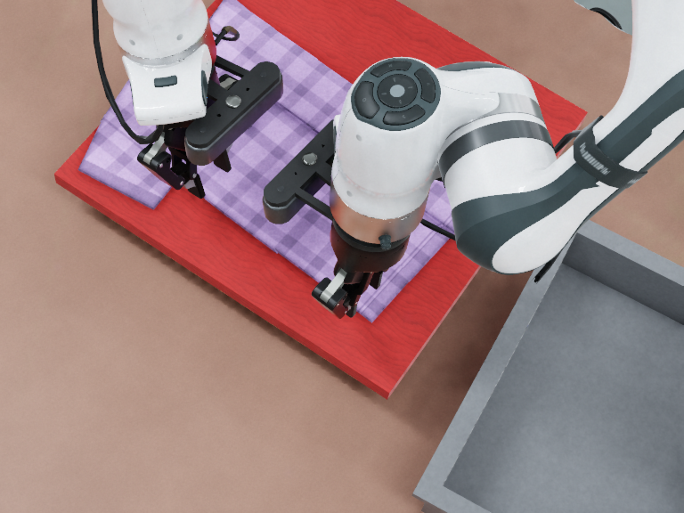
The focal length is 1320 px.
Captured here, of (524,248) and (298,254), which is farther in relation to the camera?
(298,254)

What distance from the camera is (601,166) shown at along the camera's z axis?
100.9 cm

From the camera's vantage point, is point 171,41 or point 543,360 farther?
point 543,360

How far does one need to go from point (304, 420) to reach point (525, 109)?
0.483 metres

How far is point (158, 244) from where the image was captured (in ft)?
4.680

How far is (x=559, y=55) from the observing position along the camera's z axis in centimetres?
166.5

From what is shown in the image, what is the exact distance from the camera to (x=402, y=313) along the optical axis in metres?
1.405

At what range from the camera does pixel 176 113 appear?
119.9 cm

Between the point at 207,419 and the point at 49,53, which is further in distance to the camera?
the point at 49,53

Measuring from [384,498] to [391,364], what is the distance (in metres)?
0.142

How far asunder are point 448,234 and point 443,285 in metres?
0.134

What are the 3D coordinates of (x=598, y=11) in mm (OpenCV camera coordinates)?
(333, -319, 1718)

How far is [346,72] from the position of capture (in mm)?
1540

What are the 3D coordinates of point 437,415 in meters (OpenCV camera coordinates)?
(0.104, 0.173, 1.436)

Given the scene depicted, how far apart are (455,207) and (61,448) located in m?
0.546

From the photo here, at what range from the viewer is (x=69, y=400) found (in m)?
1.410

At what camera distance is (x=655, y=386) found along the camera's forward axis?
1467mm
